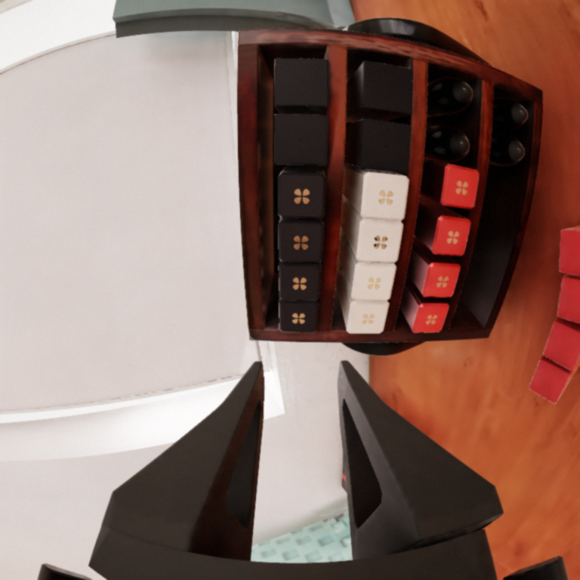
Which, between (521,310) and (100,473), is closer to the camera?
(521,310)

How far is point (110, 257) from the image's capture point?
28.1 centimetres

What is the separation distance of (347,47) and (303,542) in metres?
0.63

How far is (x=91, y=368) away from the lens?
29.3 centimetres

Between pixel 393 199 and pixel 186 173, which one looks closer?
pixel 393 199

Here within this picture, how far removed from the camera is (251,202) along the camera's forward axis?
4.88 inches

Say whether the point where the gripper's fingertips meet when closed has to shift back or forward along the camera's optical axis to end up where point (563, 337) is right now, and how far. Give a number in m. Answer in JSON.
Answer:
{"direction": "back", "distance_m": 0.017}

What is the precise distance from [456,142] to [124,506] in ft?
0.55

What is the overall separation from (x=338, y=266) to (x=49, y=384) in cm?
39.7

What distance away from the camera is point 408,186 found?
11.7cm

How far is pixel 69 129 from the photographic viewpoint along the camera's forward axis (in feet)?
0.75

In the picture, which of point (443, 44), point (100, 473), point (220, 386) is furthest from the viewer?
point (220, 386)

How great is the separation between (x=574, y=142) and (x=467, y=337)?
160 mm

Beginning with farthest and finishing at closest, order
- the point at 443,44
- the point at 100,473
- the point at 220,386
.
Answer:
the point at 220,386 > the point at 100,473 > the point at 443,44

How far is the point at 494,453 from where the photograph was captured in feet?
0.66

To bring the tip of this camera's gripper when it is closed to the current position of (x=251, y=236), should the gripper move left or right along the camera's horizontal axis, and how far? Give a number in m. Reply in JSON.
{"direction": "left", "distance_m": 0.023}

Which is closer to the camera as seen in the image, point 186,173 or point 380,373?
point 186,173

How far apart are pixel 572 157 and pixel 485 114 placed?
0.314 ft

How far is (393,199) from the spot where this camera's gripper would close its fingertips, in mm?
84

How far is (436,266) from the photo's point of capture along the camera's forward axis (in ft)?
0.43

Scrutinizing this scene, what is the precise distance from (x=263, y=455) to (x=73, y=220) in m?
0.41

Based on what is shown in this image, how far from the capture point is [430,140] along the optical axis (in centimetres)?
11.9

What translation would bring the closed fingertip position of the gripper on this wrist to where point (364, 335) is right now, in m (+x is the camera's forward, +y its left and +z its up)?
(0.049, -0.038, 0.006)

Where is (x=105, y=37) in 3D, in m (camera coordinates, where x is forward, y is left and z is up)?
(0.206, 0.242, 0.331)

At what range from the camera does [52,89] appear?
201 millimetres

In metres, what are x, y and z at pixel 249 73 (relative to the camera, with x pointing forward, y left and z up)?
(0.095, 0.017, 0.092)

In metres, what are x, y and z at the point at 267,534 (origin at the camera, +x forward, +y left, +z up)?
(0.427, 0.046, -0.501)
